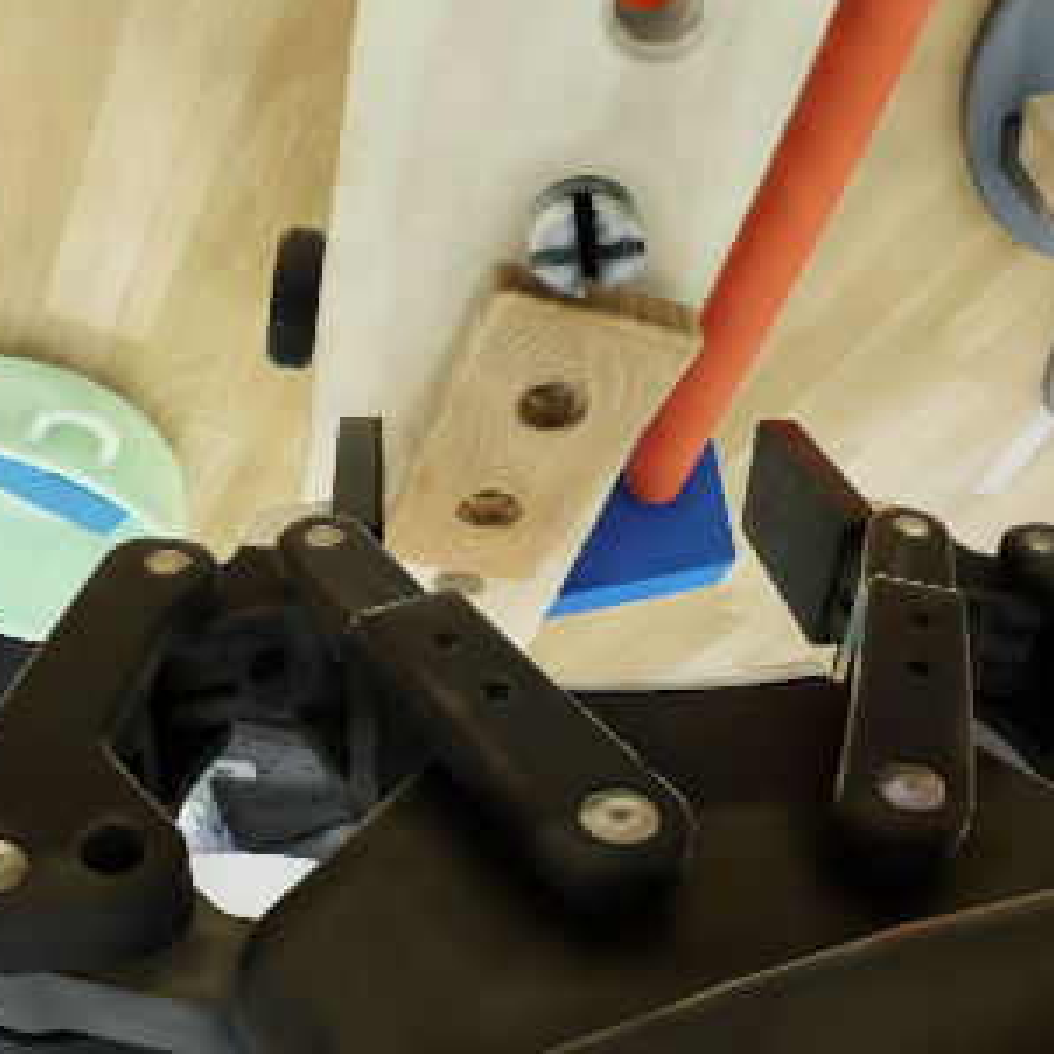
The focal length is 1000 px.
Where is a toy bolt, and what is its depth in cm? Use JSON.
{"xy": [562, 222], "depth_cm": 15.4}
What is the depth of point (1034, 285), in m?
0.33
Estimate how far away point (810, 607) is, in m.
0.14
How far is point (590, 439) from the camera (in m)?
0.20
